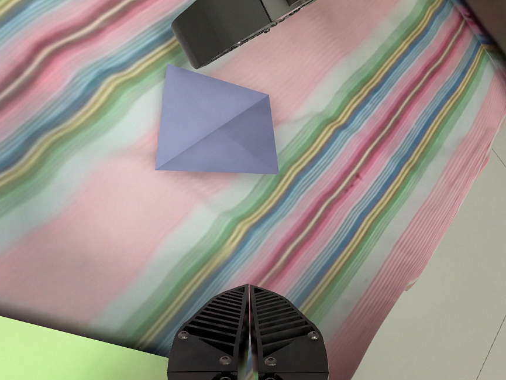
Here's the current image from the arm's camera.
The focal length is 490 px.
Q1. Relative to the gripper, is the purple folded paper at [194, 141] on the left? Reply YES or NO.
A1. YES.

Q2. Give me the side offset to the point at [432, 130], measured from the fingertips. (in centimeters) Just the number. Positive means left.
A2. -14.8

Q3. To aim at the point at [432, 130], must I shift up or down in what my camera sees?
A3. up

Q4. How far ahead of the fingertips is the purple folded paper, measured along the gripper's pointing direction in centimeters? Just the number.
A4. 9.9

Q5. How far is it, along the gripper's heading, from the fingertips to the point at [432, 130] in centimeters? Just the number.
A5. 21.3

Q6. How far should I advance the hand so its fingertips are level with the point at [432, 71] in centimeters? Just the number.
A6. 24.5

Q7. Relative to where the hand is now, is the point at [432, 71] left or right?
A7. right

